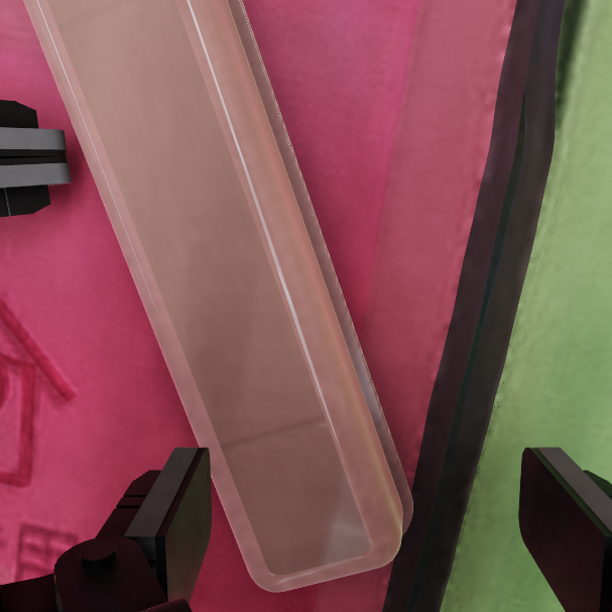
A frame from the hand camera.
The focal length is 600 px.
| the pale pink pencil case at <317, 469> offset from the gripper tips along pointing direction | 1.5 centimeters. |
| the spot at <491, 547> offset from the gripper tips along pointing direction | 4.0 centimeters. |
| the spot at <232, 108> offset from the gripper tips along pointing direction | 1.5 centimeters. |
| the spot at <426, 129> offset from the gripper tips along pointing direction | 3.8 centimeters. |
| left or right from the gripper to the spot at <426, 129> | Right. |
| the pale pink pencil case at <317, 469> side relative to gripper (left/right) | Left. |
